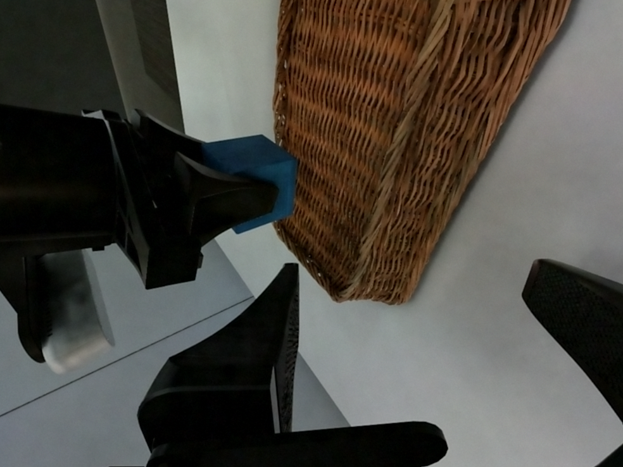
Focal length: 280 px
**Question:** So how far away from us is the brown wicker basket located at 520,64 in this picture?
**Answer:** The brown wicker basket located at 520,64 sits about 5.7 inches away.

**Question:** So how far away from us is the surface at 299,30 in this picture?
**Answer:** The surface at 299,30 sits about 8.3 inches away.

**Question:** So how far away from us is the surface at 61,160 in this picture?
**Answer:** The surface at 61,160 sits about 4.6 inches away.

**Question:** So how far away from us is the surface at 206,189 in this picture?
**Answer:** The surface at 206,189 sits about 5.5 inches away.

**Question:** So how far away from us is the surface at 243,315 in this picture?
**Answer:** The surface at 243,315 sits about 3.0 inches away.

